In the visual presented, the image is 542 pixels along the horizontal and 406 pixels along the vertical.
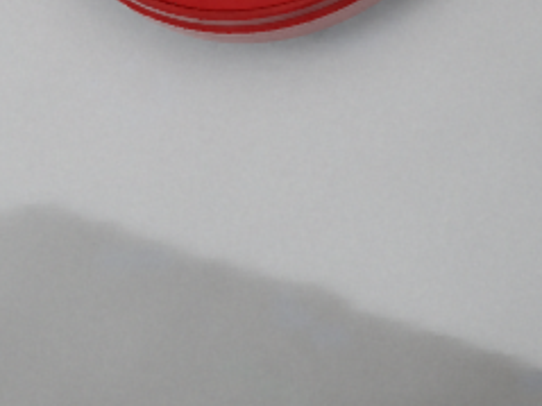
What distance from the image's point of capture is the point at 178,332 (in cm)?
12.2

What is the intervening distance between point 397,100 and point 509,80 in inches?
0.57

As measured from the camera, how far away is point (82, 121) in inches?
4.92

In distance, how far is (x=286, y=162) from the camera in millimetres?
120

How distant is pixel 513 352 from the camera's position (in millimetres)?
115

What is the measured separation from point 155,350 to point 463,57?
0.060 metres

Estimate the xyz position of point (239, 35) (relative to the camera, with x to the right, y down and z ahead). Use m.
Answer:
(-0.004, -0.023, 0.113)

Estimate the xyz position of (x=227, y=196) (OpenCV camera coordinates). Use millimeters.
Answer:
(-6, -1, 121)

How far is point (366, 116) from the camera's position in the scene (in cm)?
11.8

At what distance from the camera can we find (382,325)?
11.8 cm

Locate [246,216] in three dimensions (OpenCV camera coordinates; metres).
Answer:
(-0.004, 0.002, 0.121)

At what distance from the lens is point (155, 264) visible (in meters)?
0.123

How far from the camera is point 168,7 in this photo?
10.9cm

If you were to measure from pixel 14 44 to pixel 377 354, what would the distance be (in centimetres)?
7.2

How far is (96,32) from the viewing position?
12.5cm
